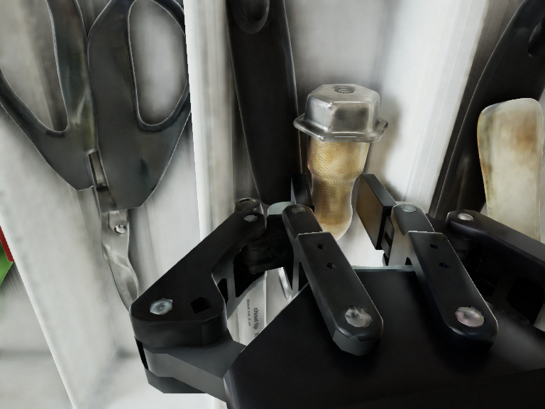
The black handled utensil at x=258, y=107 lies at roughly 15.1cm from the camera.
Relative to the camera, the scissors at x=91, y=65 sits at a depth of 13.7cm.
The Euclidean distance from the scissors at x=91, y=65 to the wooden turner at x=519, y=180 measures 19.9cm.
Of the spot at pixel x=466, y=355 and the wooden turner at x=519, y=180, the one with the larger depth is the wooden turner at x=519, y=180.
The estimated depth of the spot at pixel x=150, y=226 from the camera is 20.2cm.
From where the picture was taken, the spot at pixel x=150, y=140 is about 16.3cm away.
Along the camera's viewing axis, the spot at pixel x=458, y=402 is 4.1cm out.
